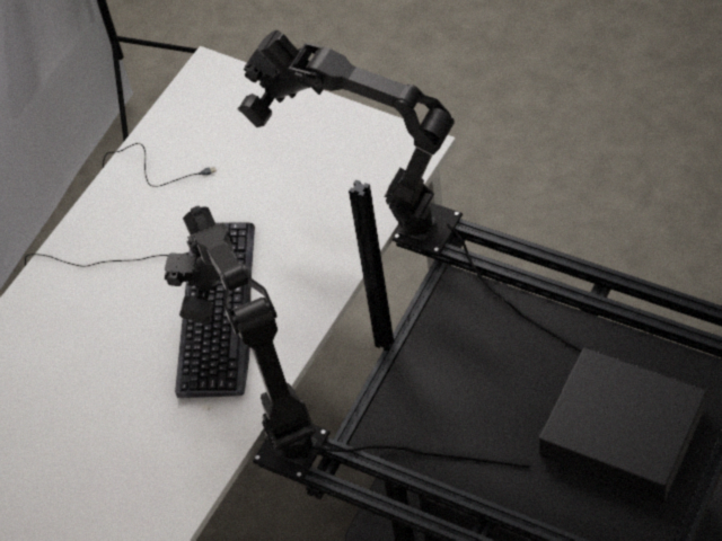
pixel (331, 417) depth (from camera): 416 cm
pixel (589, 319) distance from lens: 337 cm
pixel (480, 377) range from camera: 332 cm
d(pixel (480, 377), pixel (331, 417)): 91 cm
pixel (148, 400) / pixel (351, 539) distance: 67 cm
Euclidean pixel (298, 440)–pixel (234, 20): 217 cm
